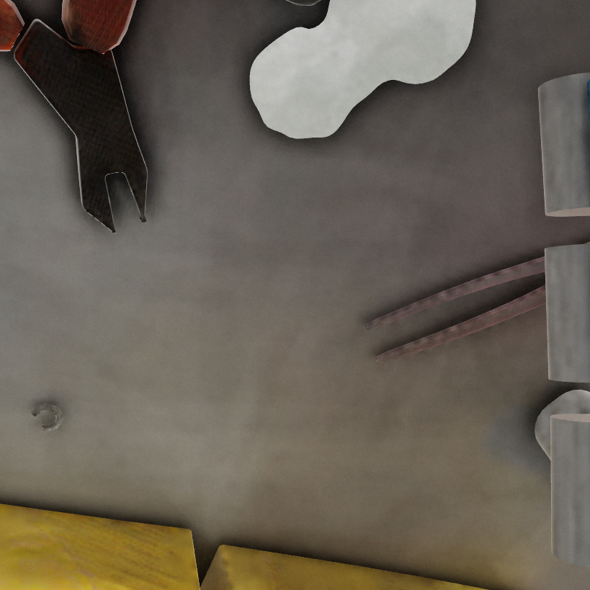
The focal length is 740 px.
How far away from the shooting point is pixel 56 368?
0.550ft

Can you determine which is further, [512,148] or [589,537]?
[512,148]

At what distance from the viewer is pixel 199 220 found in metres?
0.162

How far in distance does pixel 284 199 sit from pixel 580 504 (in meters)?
0.086

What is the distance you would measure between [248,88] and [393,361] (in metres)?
0.077

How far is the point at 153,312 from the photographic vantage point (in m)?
0.168

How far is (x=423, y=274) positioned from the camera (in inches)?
7.07

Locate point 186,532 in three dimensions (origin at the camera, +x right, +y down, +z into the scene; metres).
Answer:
(-0.027, 0.060, 0.189)

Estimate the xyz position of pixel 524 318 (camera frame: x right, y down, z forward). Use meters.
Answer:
(0.060, 0.006, 0.191)

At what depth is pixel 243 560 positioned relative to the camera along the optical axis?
191mm

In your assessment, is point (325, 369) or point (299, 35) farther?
point (325, 369)

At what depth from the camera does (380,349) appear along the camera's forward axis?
0.185 m

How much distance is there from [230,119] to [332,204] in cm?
3.0

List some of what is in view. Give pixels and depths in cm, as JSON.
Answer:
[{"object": "orange pliers", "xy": [58, 63], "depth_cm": 13.6}, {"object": "pink tweezers", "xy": [508, 312], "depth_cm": 18.5}, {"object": "white two-lobed blob", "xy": [404, 29], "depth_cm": 13.3}]

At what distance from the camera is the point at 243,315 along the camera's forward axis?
173 millimetres

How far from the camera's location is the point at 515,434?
20.5 cm

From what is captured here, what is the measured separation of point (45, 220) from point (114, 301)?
0.076 feet

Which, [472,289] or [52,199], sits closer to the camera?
[52,199]
